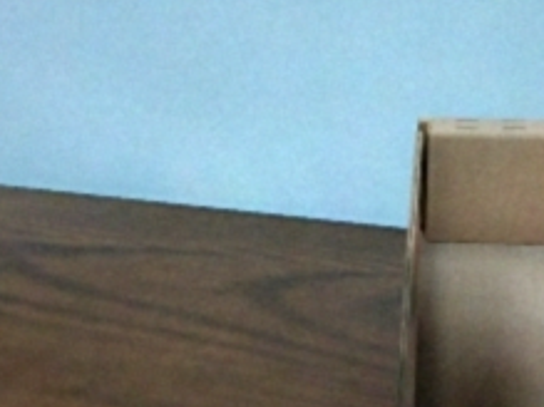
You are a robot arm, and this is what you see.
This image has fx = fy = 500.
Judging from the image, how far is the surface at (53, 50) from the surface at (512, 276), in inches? about 16.6 in
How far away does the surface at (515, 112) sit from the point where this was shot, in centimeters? about 33.0 cm
